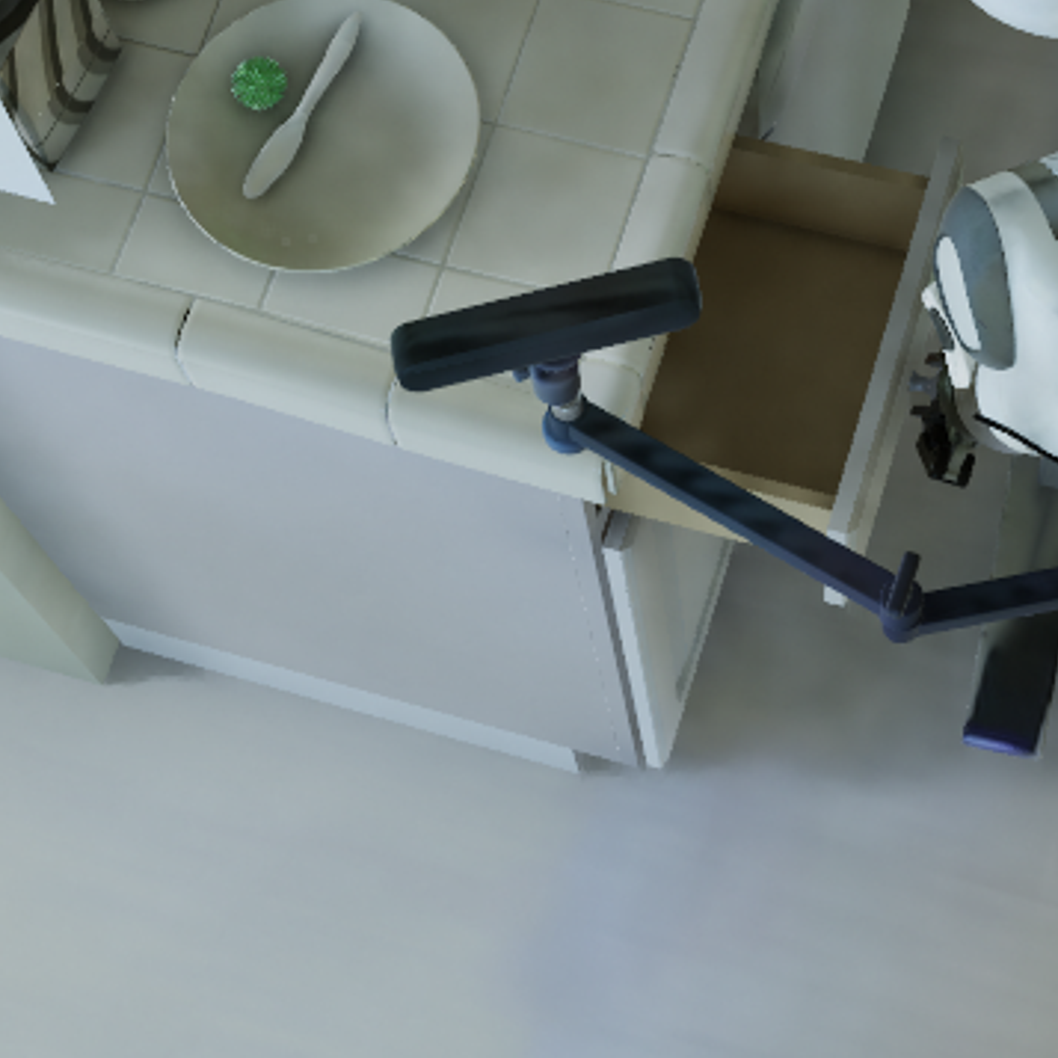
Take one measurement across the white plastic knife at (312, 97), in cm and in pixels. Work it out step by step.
True size ≈ 14.7 cm
Opposite edges: (248, 197), (361, 22)
Size in pixels = sqrt((361 - 248)^2 + (197 - 22)^2) = 208 px
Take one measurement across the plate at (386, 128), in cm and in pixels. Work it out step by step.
True size ≈ 21.6 cm
Opposite edges: (166, 131), (480, 131)
Size in pixels = 480 - 166 = 314 px
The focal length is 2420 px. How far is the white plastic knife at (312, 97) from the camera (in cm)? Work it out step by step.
Depth = focal length * true size / size in pixels = 2420 * 14.7 / 208 = 171.0 cm
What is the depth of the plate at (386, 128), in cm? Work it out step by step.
Depth = focal length * true size / size in pixels = 2420 * 21.6 / 314 = 166.5 cm
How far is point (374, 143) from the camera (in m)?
1.666
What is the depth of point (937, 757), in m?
2.462
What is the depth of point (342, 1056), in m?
2.431
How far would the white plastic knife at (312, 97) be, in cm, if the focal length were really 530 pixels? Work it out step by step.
Depth = focal length * true size / size in pixels = 530 * 14.7 / 208 = 37.5 cm
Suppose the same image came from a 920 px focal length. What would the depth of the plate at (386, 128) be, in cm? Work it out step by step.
Depth = focal length * true size / size in pixels = 920 * 21.6 / 314 = 63.3 cm
